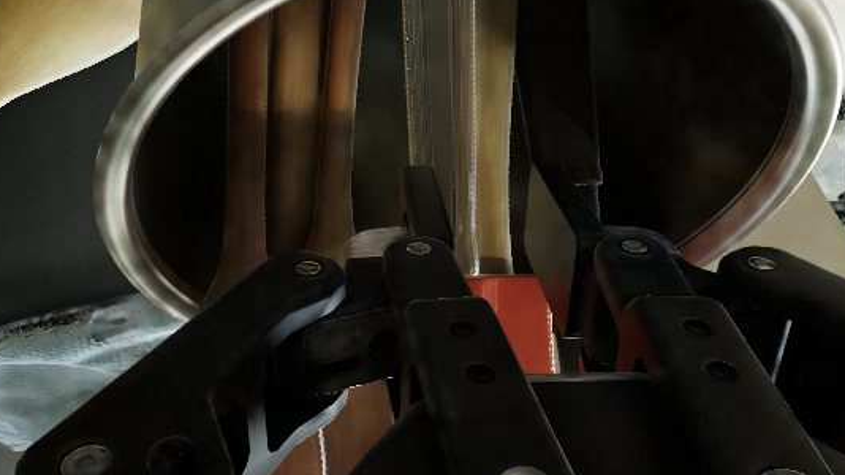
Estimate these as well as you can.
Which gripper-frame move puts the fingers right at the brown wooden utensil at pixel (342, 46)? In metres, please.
0.031 m left; 0.028 m up; 0.031 m forward

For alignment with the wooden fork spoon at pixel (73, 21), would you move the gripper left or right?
left

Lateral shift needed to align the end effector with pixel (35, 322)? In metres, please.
0.228 m left

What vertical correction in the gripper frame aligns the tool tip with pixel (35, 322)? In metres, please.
0.202 m down

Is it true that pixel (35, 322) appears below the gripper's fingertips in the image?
yep

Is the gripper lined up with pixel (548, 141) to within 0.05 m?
yep

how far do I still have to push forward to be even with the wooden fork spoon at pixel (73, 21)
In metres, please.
0.138 m

